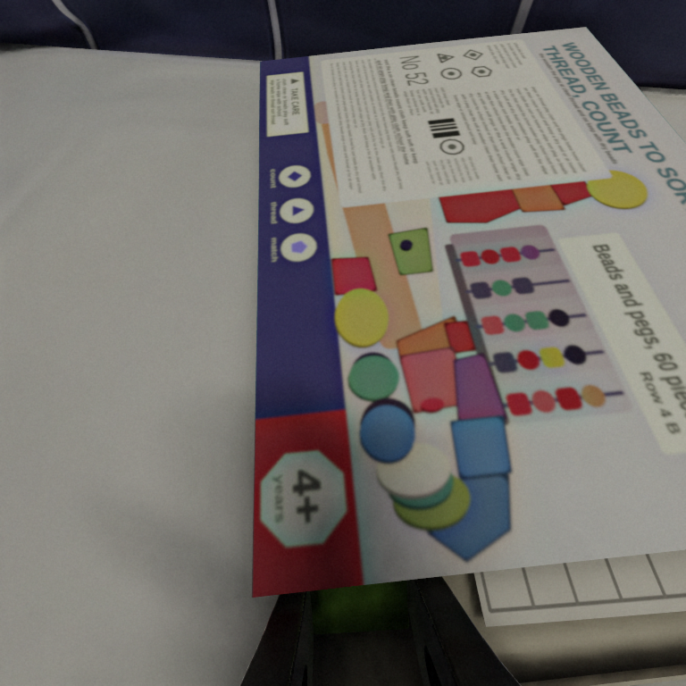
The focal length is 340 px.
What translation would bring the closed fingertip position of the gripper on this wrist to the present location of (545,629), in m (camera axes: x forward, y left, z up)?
(0.002, -0.052, -0.018)

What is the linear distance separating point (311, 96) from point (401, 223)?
87 mm

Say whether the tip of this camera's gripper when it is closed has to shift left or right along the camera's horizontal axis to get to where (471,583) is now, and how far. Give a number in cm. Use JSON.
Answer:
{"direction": "right", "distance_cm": 3.3}

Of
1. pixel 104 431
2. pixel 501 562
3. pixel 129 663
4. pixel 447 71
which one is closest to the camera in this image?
pixel 501 562

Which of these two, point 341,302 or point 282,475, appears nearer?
point 282,475

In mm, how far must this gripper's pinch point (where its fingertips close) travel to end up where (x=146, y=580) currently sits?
66

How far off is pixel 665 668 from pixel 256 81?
320mm

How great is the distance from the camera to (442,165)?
130 mm

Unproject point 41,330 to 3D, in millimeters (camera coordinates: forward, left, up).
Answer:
(143, 129, 6)

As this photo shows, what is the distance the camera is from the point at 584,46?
0.530 ft

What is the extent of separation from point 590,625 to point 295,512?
0.089 meters

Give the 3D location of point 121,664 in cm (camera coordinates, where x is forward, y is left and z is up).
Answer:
(9.4, 6.2, -9.0)

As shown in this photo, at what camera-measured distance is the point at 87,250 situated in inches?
6.38

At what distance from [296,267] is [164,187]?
0.393 ft

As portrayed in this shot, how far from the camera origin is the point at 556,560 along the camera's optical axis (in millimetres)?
74

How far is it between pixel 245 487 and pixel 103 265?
0.125m

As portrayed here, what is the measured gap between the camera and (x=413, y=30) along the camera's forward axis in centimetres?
20.4

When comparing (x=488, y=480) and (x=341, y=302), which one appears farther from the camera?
(x=341, y=302)

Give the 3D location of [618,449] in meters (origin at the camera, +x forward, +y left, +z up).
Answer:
(0.083, -0.068, -0.026)

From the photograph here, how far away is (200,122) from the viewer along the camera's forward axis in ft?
0.667

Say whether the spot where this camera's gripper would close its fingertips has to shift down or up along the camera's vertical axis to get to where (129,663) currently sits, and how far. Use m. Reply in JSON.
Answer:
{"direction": "down", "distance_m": 0.029}

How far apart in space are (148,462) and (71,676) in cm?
5.7

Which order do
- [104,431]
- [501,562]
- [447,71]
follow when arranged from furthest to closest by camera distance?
[447,71] > [104,431] > [501,562]

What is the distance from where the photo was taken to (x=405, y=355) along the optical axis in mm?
96

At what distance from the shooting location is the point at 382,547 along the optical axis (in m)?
0.076

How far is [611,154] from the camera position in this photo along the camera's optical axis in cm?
12.8

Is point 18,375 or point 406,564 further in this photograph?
point 18,375
